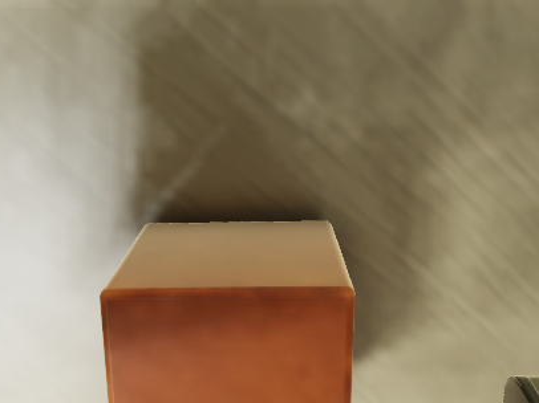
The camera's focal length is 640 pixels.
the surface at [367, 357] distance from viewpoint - 143 mm
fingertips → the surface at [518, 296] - 72 mm
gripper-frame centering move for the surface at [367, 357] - right 31 mm, down 11 mm
